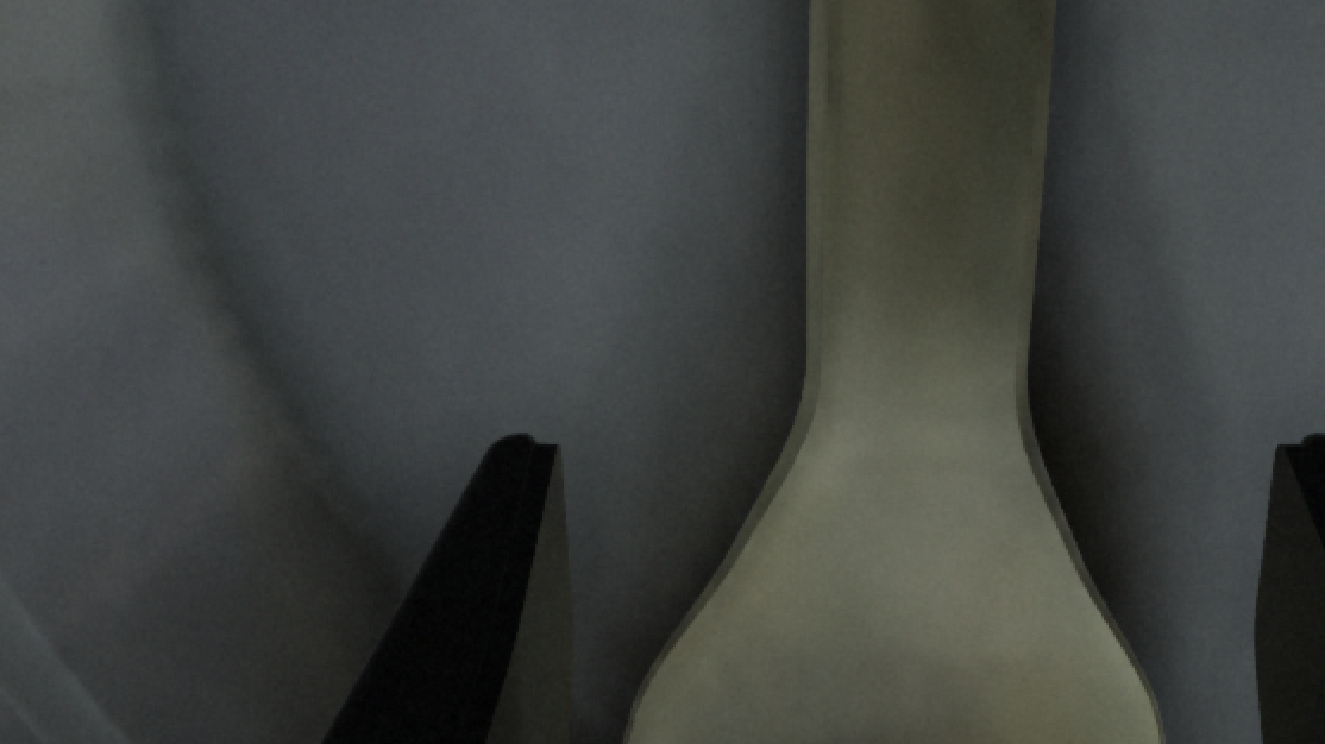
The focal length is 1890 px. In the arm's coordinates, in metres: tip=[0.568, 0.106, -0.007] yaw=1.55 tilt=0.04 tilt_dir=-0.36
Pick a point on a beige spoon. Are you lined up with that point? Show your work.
Beige spoon: pixel (912, 633)
Spot straight below the gripper: (905, 376)
Error right in the image ≈ 0.000 m
Error up in the image ≈ -0.024 m
Image right, in the arm's axes = (cos(yaw), sin(yaw)) = (cos(1.55), sin(1.55)) = (0.021, 1.000)
Image up, in the arm's axes = (-sin(yaw), cos(yaw)) = (-1.000, 0.021)
Move = error right · image right + error up · image up = 0.000 · (0.021, 1.000) + (-0.024) · (-1.000, 0.021) = (0.024, -0.001) m
Goal = tip + move = (0.568, 0.106) + (0.024, -0.001) = (0.592, 0.105) m
Length of the move = √(0.024² + (-0.001)²) = 0.024 m
Lined up (within 0.02 m)? 0.024 ≥ 0.02, so no
